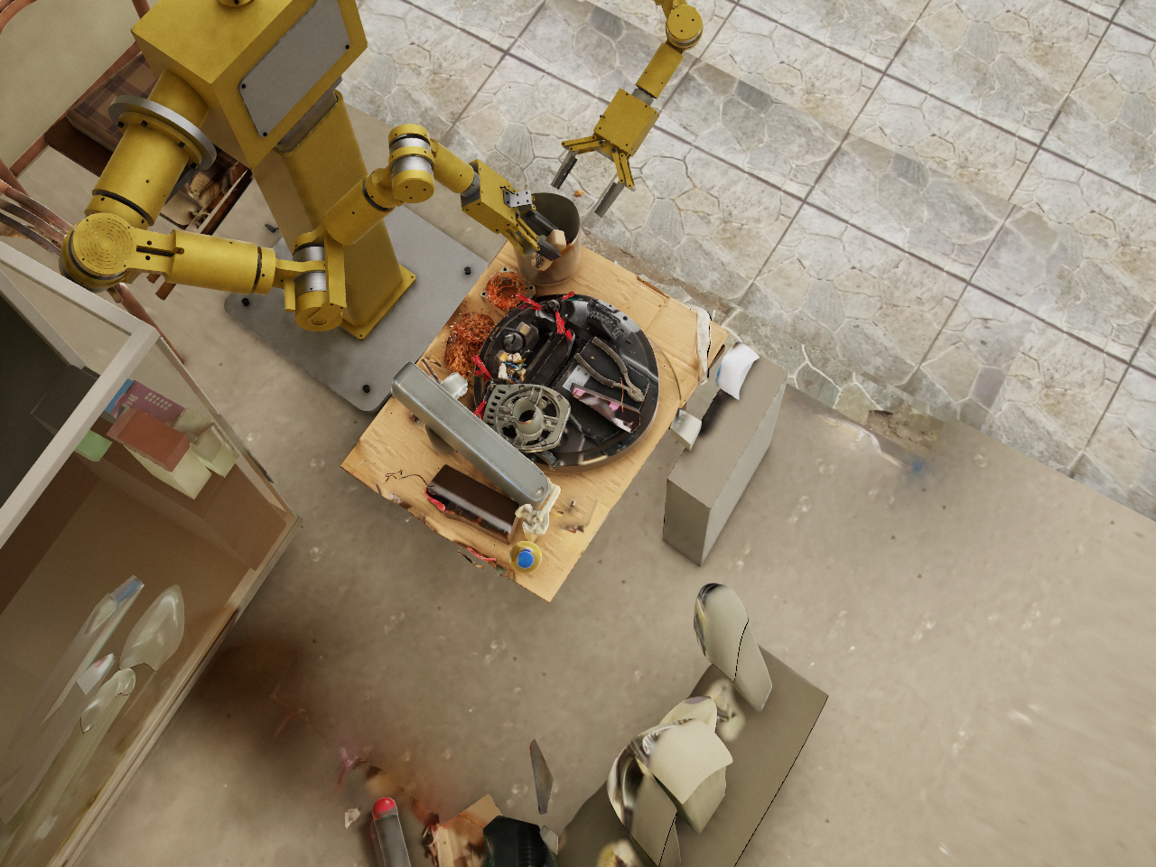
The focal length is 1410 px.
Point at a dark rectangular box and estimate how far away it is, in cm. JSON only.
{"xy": [466, 492], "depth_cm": 251.9}
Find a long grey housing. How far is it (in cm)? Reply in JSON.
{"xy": [443, 409], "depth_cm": 247.0}
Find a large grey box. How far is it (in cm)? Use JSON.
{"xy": [720, 438], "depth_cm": 261.2}
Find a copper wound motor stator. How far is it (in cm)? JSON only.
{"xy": [504, 309], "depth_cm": 264.5}
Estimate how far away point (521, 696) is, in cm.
286.9
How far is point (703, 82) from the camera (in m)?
3.458
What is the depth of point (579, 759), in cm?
282.2
